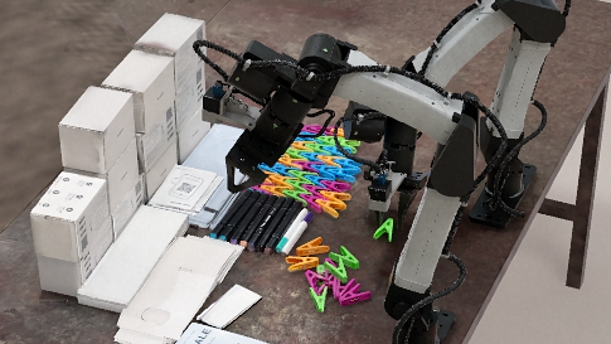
Relative to the camera, the box at <150, 182> sits at a depth of 2.87 metres.
Looking at point <382, 77> and point <433, 59>, what sits nearer the lens is point <382, 77>.
The range from the camera to point <149, 295> is 2.68 metres.
Looking through the camera, point <82, 276> is about 2.67 metres away.
